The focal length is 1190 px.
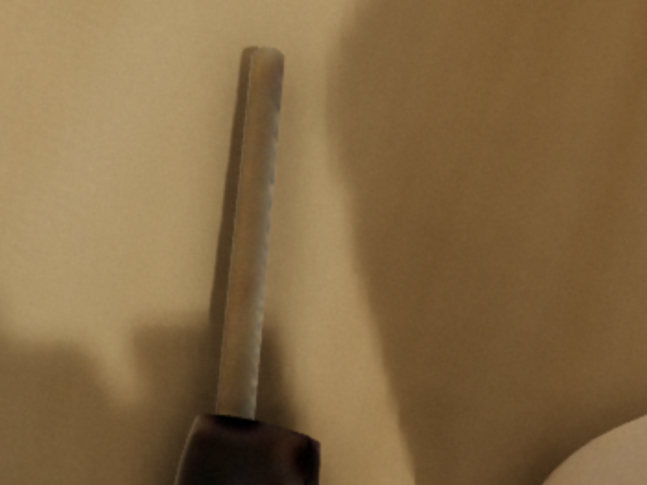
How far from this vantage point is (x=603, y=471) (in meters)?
0.152

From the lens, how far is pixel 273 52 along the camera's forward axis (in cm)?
18.1

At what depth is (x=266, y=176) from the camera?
0.567ft

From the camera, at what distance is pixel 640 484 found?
0.453ft

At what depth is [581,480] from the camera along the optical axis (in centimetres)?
15.7

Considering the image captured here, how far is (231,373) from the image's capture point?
0.524 feet

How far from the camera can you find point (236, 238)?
16.9 centimetres

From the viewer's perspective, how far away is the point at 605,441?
0.541 ft

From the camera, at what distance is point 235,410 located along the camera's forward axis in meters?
0.158
